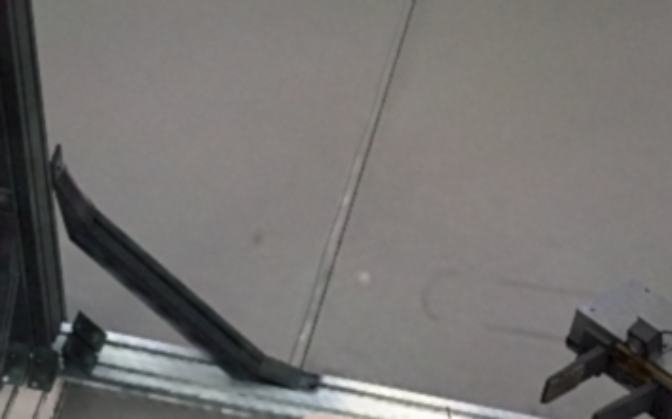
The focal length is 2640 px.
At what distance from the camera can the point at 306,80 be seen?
13.177 ft

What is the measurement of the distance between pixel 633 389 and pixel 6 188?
1.27 m

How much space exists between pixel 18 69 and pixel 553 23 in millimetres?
1160

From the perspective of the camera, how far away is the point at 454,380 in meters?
3.60

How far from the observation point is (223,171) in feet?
12.73

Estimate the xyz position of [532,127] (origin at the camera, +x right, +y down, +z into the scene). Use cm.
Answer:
(29.3, -12.2, 394.7)

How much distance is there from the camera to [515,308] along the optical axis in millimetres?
3697

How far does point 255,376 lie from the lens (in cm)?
353.3

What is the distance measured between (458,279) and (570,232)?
0.618 feet

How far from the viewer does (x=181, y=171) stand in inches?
152.76

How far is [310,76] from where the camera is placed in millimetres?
4022

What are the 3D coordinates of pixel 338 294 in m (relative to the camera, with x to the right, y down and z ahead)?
(0.004, 0.120, 3.712)

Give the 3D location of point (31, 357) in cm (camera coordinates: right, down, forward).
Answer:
(-41.0, 19.9, 355.0)

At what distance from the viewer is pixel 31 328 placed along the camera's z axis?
3.55m

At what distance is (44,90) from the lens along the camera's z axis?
13.120ft
